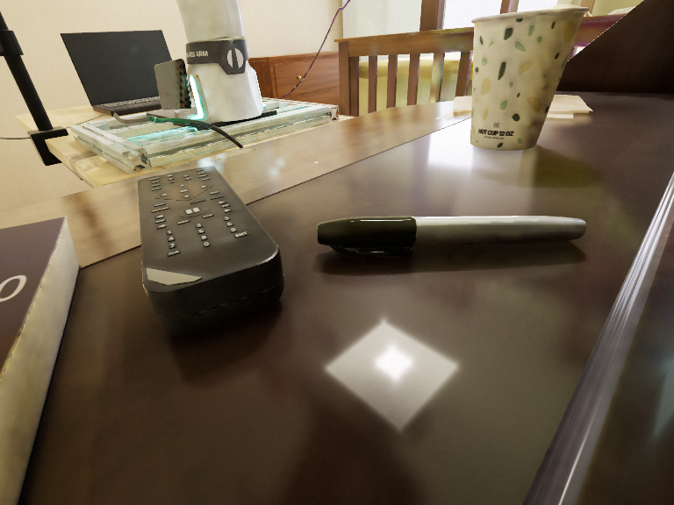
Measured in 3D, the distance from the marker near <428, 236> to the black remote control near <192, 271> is 113 mm.
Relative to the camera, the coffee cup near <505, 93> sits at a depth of 312 mm.
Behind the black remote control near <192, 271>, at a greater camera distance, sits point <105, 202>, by 221 mm.
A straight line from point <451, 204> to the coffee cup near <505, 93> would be 148 mm long.
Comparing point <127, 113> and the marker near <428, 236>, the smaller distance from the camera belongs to the marker near <428, 236>.
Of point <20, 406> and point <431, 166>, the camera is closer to point <20, 406>.
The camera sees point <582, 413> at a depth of 103 mm.
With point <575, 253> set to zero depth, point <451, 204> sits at 59 mm.
